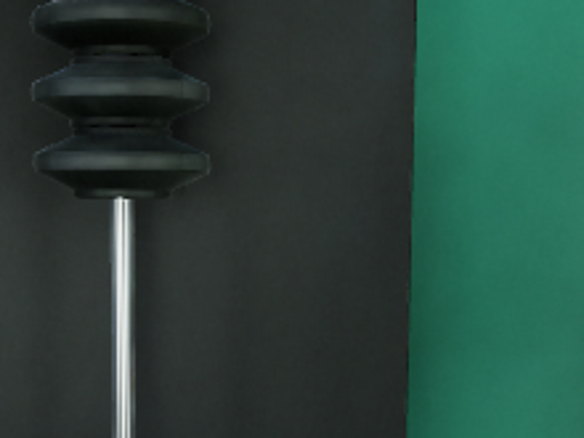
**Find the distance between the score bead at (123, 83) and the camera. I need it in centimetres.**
18

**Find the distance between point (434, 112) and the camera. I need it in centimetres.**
34

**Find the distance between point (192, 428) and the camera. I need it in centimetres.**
22

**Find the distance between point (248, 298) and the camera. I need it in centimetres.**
22

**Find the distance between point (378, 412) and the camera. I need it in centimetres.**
22

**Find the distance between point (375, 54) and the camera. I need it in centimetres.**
22

